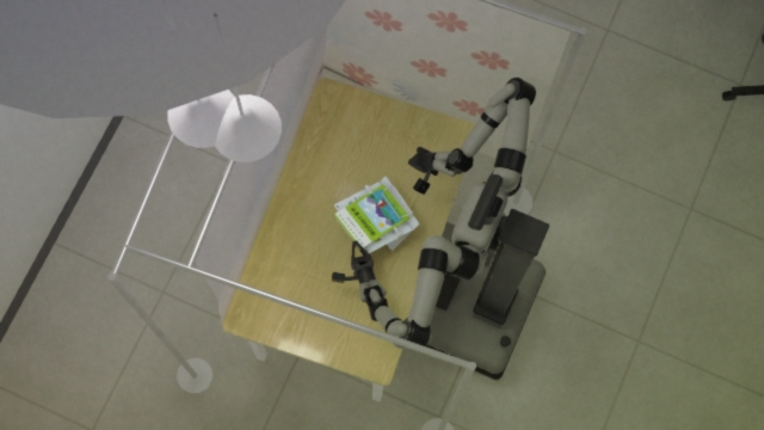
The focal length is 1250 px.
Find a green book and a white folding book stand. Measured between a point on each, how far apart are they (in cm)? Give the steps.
Green book: at (369, 215), depth ≈ 413.5 cm
White folding book stand: at (400, 232), depth ≈ 415.7 cm
Gap across the image ≈ 11.7 cm
Depth gap = 415.7 − 413.5 = 2.2 cm
Straight-line distance = √(gap across the image² + depth gap²) = √(11.7² + 2.2²) = 11.9 cm
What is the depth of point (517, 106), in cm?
377.4
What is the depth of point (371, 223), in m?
4.123
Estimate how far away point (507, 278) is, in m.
4.147
